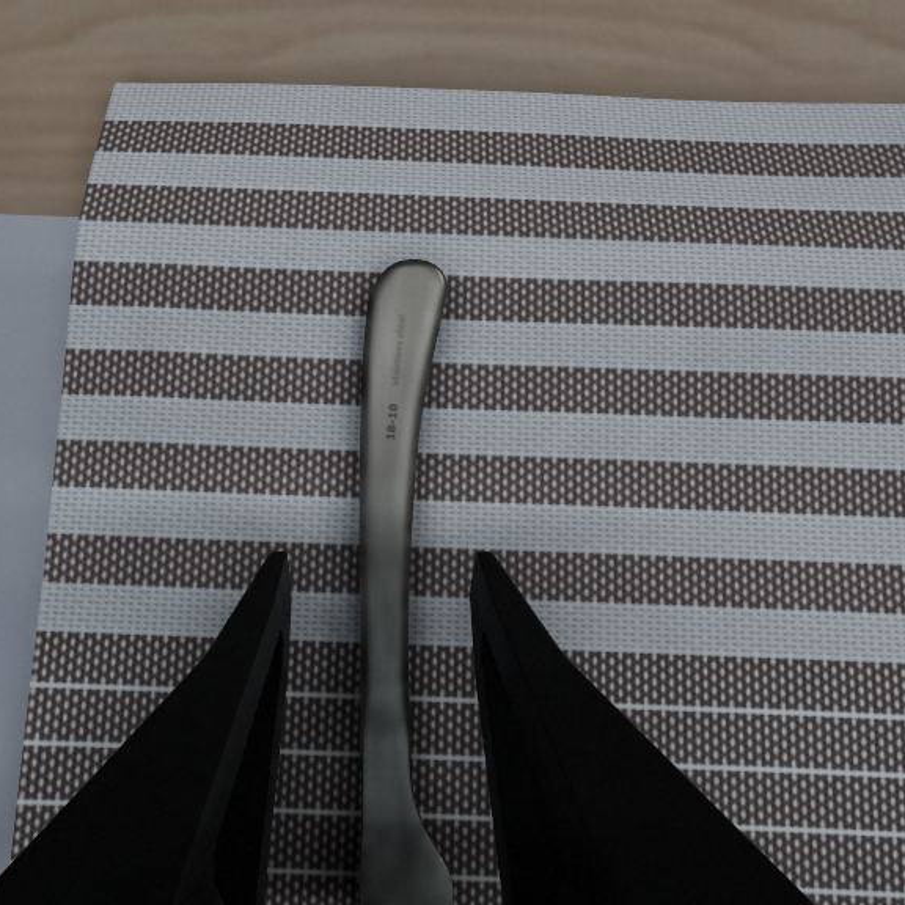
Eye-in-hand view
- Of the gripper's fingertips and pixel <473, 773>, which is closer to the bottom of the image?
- Pixel <473, 773> is closer to the bottom edge than the gripper's fingertips.
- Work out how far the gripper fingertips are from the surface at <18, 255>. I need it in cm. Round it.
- Looks like 12 centimeters.
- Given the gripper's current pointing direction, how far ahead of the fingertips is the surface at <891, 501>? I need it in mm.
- That'd be 27 millimeters.
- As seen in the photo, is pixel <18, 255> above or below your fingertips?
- In the photo, pixel <18, 255> is above the fingertips.
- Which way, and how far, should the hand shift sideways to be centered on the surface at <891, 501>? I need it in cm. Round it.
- Should be 12 centimeters right.
